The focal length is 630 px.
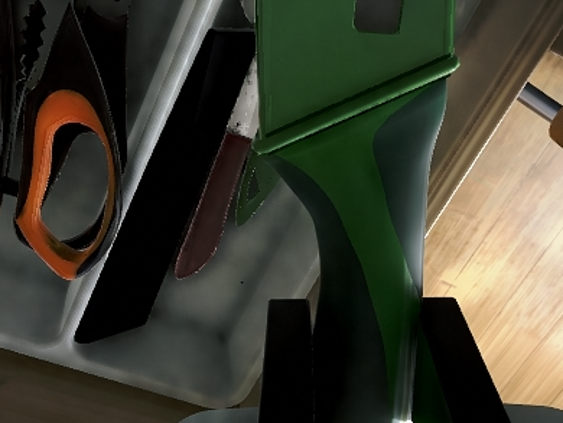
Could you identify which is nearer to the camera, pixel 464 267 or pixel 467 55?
pixel 467 55

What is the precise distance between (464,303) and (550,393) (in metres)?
0.37

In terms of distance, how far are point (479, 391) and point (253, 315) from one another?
269 millimetres

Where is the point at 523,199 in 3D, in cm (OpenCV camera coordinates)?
(47.1, -2.3, 120.5)

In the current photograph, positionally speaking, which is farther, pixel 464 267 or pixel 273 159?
pixel 464 267

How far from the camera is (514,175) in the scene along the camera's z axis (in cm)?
117.8

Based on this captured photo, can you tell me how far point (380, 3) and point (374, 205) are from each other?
0.091 ft

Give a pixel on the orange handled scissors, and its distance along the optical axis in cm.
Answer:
(0, 36), 24.7 cm

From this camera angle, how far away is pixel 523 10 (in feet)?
0.73

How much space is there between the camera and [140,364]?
332 millimetres

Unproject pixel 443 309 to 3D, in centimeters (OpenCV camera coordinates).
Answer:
(2.6, 1.6, 10.1)

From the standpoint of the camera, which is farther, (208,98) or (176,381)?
(176,381)

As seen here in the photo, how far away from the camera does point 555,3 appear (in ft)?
0.69

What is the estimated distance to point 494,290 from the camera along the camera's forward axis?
4.271ft

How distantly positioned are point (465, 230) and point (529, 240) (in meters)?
0.14

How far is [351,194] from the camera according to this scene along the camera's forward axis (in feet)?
0.30

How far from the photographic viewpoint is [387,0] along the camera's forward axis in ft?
0.27

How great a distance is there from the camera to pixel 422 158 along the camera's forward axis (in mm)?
89
